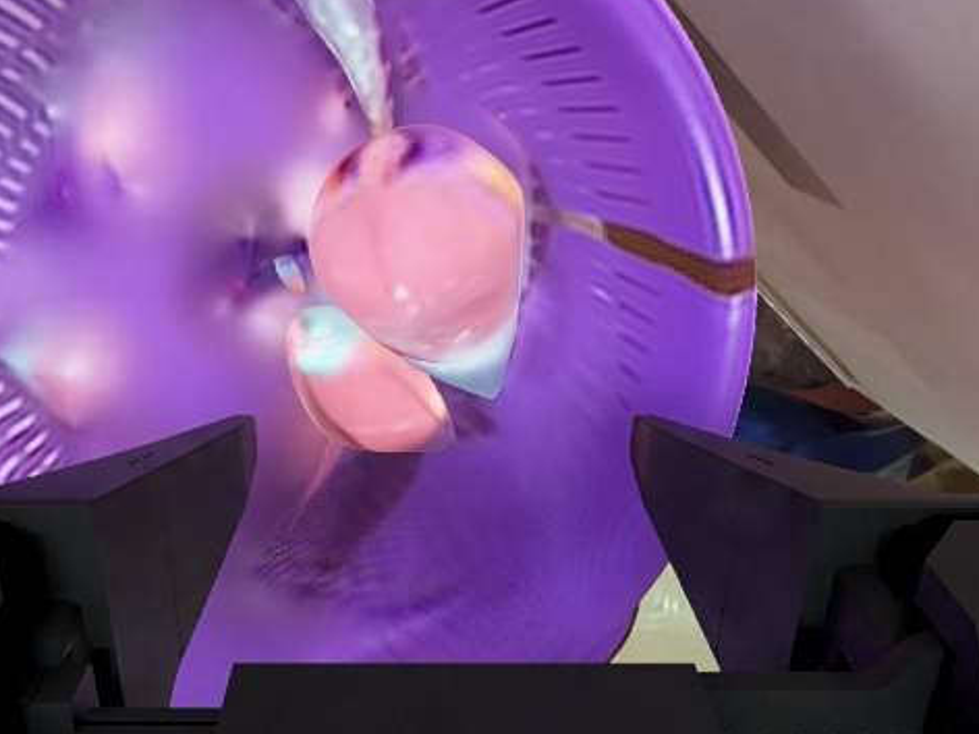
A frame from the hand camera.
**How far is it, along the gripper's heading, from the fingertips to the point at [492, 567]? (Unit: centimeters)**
8.6 centimeters

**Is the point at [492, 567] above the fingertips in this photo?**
No

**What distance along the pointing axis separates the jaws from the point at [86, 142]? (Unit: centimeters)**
11.4 centimeters

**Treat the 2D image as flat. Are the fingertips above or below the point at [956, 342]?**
Below

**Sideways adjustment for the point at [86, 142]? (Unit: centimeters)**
Left 11.1 centimeters

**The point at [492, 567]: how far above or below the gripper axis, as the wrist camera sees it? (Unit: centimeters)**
Down 10.4 centimeters

